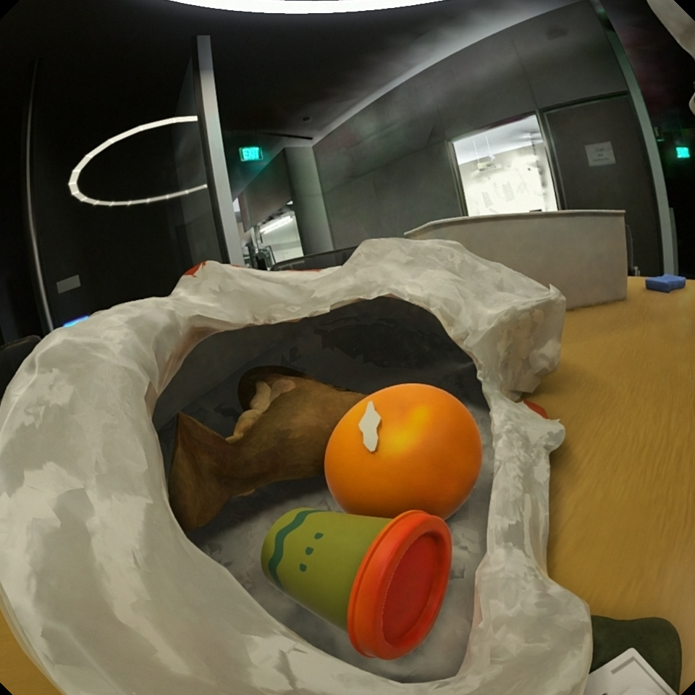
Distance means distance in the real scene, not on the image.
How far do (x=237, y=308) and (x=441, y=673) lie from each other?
7.59 inches

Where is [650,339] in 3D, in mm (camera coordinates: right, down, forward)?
(355, -11, 272)

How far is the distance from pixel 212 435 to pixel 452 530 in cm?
11.4

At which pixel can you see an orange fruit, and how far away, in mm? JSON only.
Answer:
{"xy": [398, 455], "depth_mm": 118}

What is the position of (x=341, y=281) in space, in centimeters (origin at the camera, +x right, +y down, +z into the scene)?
(-0.4, -4.6, 22.8)

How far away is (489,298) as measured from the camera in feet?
0.78

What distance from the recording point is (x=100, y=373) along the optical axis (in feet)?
0.27

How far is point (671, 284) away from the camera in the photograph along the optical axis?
1.391 feet

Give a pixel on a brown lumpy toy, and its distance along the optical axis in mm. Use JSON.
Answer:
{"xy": [276, 423], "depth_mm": 164}

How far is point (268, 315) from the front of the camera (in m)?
0.19

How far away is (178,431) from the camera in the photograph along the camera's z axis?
0.361 ft

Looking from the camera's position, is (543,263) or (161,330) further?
(543,263)

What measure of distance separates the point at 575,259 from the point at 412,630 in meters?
0.54

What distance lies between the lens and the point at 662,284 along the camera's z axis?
431mm

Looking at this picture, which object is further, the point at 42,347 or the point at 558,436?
the point at 558,436

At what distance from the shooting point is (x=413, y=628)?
81mm

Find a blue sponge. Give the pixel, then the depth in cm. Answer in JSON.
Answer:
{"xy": [672, 284], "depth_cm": 42.7}

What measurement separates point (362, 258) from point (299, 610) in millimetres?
226

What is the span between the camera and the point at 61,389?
6.9 centimetres

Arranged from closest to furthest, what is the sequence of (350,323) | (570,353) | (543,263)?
(570,353), (350,323), (543,263)
